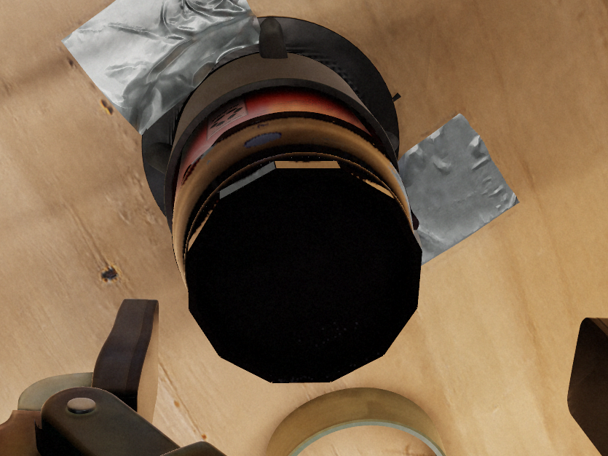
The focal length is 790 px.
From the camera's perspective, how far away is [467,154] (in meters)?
0.335

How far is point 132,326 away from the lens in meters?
0.140

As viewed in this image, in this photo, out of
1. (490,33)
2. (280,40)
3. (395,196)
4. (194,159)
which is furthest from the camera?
(490,33)

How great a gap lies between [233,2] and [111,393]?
0.716 ft

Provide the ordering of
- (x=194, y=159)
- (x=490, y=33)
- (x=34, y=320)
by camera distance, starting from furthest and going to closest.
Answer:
(x=34, y=320), (x=490, y=33), (x=194, y=159)

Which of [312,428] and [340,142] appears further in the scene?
[312,428]

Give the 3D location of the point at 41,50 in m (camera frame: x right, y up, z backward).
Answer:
(-0.103, 0.070, -0.302)

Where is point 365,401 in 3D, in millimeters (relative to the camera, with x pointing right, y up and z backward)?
(27, -78, -357)

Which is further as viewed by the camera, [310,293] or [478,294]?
[478,294]

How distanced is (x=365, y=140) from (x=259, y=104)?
37mm

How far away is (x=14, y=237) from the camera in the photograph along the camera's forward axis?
32.7 cm

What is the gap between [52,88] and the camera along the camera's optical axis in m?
0.308

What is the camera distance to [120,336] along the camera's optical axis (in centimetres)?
13.6

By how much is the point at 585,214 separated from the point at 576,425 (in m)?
0.107

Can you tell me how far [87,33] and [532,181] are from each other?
195 mm

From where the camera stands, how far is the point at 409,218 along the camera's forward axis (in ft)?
0.714

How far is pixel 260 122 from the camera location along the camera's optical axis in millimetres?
218

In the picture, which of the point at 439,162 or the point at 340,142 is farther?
the point at 439,162

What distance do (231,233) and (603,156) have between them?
0.205 metres

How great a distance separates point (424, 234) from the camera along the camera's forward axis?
34.5 centimetres

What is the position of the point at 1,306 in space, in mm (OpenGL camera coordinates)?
(-132, -34, -337)

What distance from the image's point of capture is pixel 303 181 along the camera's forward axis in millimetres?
199

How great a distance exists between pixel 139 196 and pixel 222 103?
0.301 feet
